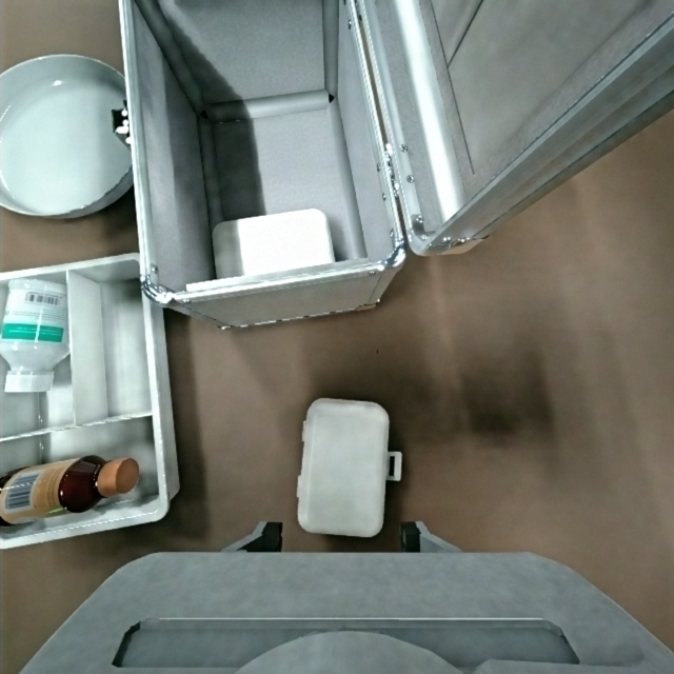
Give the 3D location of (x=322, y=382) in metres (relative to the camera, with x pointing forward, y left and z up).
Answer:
(0.275, 0.014, -0.046)

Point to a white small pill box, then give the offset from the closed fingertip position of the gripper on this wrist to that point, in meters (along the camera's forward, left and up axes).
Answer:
(340, 494), offset (0.048, 0.000, -0.003)

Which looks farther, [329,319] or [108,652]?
[329,319]

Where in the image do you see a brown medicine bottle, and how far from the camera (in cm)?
(75, 494), 21.7 cm

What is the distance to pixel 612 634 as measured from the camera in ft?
0.27

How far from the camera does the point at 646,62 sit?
6.0 cm

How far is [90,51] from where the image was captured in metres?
0.32

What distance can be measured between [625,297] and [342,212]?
0.32 metres

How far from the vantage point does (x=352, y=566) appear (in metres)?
0.12

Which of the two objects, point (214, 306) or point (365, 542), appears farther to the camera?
point (365, 542)

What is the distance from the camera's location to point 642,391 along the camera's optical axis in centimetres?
27.8

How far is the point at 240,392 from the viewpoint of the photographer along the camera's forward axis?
272 mm

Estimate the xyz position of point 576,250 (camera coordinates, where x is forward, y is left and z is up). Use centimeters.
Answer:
(29.6, -26.2, 9.5)

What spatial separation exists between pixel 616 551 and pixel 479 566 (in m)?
0.27

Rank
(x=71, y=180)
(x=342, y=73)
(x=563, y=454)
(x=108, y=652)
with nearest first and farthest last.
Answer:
1. (x=108, y=652)
2. (x=342, y=73)
3. (x=563, y=454)
4. (x=71, y=180)

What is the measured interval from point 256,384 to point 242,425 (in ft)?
0.14

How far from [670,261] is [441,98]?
0.33 metres

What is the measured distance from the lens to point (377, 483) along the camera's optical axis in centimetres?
22.7

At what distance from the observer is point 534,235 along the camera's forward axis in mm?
297
